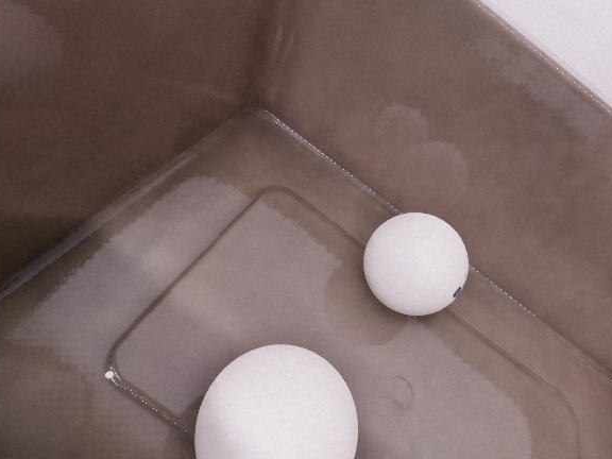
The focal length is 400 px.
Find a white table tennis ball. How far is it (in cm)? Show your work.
Pixel: (431, 260)
Endpoints: (379, 227), (452, 300)
Size in the image = sqrt((452 - 379)**2 + (300 - 227)**2) = 103 px
Actual size ~ 3.8 cm
Depth = focal length * actual size / size in the image = 400 * 3.8 / 103 = 14.8 cm
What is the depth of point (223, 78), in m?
0.160
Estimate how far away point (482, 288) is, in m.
0.203
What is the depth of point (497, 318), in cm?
19.6
